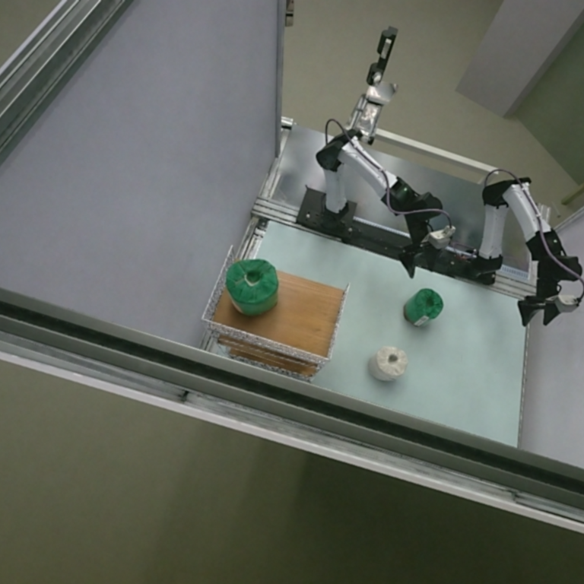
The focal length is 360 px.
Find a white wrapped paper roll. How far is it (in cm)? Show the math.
Location: (384, 366)
Edge pixels: (375, 377), (401, 350)
Span in the image = sqrt((401 - 375)^2 + (377 - 350)^2) = 37 px
Physical span ≈ 13.6 cm
Depth = focal length * physical span / span in the image = 360 * 13.6 / 37 = 132.3 cm
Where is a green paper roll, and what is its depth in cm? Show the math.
Location: (417, 312)
Edge pixels: (406, 321), (439, 294)
Span in the image = sqrt((439 - 406)^2 + (321 - 294)^2) = 43 px
Physical span ≈ 15.7 cm
Depth = focal length * physical span / span in the image = 360 * 15.7 / 43 = 131.4 cm
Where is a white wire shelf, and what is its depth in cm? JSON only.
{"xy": [246, 341], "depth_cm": 88.1}
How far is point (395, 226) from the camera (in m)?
1.534
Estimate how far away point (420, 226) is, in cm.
107.5
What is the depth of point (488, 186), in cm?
123.2
